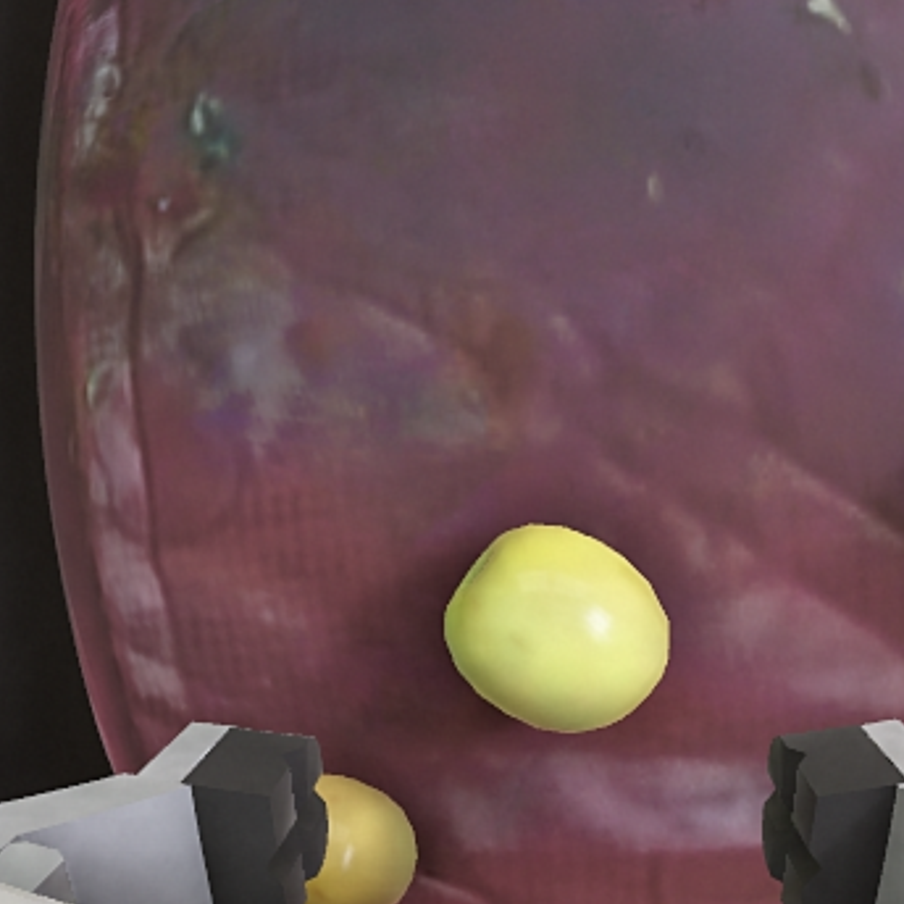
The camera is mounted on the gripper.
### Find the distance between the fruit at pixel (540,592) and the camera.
106 mm

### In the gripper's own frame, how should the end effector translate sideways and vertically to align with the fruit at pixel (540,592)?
Left by 1 mm, up by 18 mm

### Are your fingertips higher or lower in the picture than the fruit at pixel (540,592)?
Lower

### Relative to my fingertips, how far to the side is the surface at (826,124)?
Right by 51 mm

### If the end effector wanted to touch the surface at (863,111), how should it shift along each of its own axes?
Right by 58 mm, up by 95 mm, forward by 52 mm

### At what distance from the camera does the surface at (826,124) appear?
136 mm

